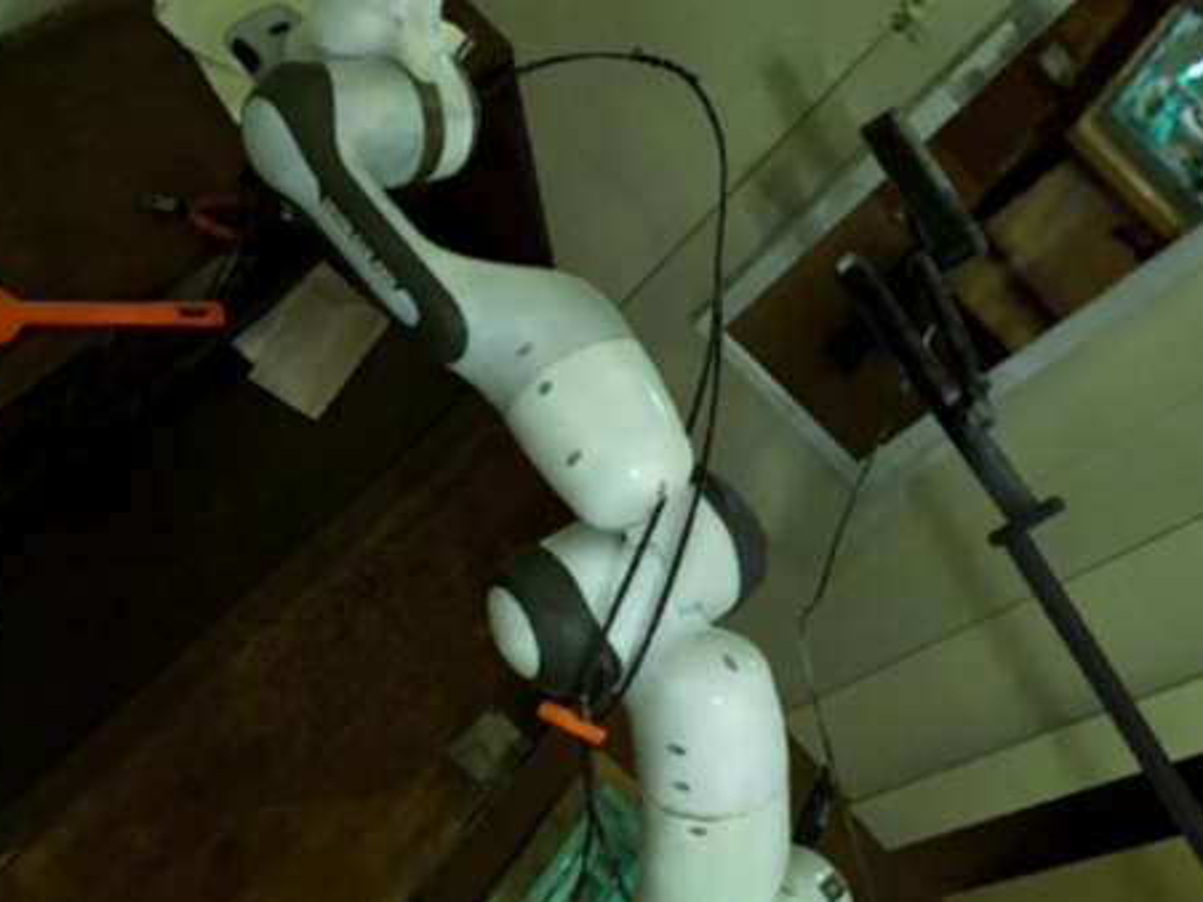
Would the folded paper at <308, 342> go between two walls 0.3 meters apart? Yes or no? -> Yes
